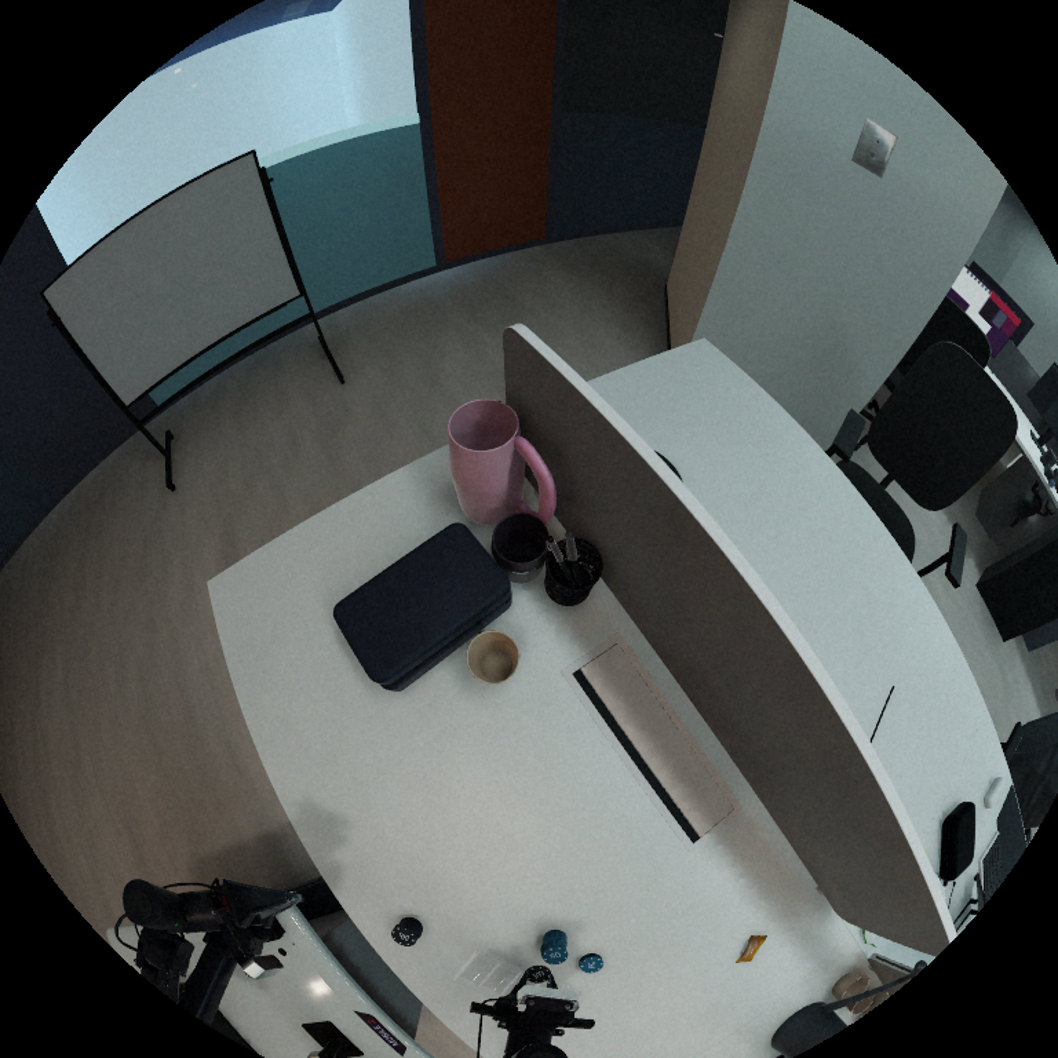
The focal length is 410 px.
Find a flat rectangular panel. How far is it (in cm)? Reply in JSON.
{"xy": [613, 683], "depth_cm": 61.9}
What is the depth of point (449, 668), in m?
0.626
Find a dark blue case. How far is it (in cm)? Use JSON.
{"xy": [440, 571], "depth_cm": 61.1}
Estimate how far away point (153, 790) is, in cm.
96.3
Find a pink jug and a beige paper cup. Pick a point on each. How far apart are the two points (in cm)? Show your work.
Pink jug: at (481, 482), depth ≈ 61.1 cm
Beige paper cup: at (500, 653), depth ≈ 63.3 cm
Offset across the image ≈ 27.2 cm
Depth offset = 63.3 - 61.1 = 2.2 cm
Straight-line distance = √(offset across the image² + depth offset²) = √(27.2² + 2.2²) = 27.3 cm
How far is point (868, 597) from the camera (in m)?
0.685
